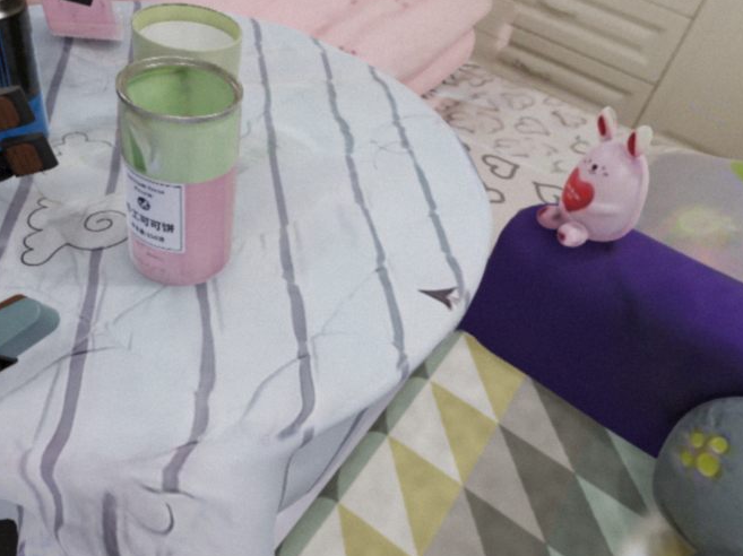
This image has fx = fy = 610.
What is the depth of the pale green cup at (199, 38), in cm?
42.9
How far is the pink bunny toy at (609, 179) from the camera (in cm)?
71.2
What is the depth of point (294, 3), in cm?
126.3
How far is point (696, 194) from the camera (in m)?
1.249
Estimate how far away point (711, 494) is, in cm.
66.7
